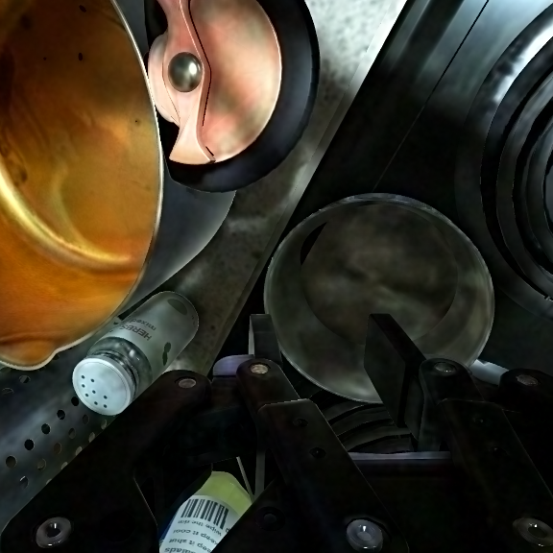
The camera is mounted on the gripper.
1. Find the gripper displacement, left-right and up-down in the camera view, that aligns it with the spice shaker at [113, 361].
Left by 3.9 in, then down by 2.6 in
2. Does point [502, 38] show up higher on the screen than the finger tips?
Yes
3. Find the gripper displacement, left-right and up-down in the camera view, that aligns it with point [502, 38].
Right by 3.8 in, then up by 4.2 in
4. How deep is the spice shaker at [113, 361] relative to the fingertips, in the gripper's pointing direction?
4.2 in
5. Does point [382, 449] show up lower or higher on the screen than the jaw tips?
Lower
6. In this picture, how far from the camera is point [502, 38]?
8.9 in
